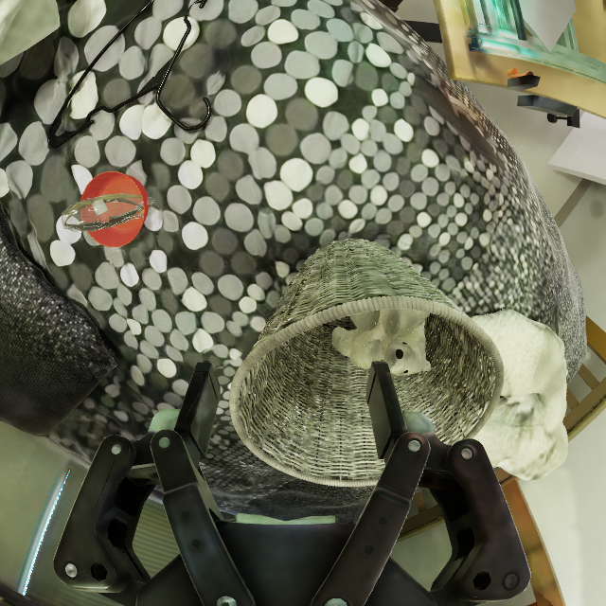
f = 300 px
Operator: Nearer to camera: the woven wicker basket at (357, 274), or the clear plastic packet at (125, 206)?
Robot: the woven wicker basket
Operator: I'd like the distance from the camera to pixel (410, 208). Use meters. A rough figure will do.
Robot: ~0.43 m
Operator: In three-dimensional space, how far apart are the woven wicker basket at (357, 274) and pixel (205, 187)? Use meters. A rough figure will do.
Robot: ~0.28 m
Operator: From this vantage point, how far off is the black hanger at (159, 82)? Use meters. A rough figure will do.
Robot: ~0.30 m
